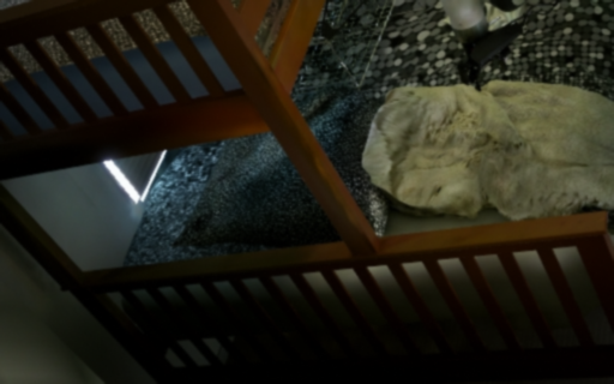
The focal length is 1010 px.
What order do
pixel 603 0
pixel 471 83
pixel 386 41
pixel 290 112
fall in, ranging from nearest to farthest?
pixel 290 112, pixel 471 83, pixel 603 0, pixel 386 41

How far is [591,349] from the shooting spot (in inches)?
104.77

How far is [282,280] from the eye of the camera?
2885 millimetres

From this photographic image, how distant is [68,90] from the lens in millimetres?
2388

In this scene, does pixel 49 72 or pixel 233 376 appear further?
pixel 233 376

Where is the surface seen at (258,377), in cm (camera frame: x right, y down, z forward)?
(-15.4, 58.9, 320.1)

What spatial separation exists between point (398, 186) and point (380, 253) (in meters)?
0.30

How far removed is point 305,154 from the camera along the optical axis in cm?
233.3

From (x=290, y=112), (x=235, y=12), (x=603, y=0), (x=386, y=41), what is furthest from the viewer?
(x=386, y=41)

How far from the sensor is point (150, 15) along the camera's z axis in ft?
7.74

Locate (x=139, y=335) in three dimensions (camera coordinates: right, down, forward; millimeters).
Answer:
(-536, 459, 3223)

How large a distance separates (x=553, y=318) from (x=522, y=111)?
0.59m

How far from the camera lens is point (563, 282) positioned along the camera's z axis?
8.143 feet

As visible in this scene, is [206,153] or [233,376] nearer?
[233,376]

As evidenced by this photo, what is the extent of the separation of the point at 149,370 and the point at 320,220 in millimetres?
936

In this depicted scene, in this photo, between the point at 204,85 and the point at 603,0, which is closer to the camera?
the point at 204,85

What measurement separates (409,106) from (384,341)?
102.7cm

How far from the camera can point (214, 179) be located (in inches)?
122.82

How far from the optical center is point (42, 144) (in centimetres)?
255.8

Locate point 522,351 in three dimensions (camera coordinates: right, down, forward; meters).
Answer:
(0.587, 0.433, 2.745)

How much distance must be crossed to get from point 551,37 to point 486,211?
2.216 ft

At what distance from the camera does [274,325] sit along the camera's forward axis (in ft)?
9.72

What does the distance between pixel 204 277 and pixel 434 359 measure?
697 millimetres
